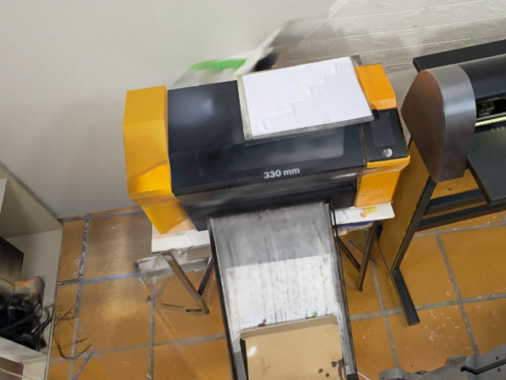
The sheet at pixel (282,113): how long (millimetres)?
approx. 335 mm

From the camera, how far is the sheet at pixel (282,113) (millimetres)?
approx. 1086 mm

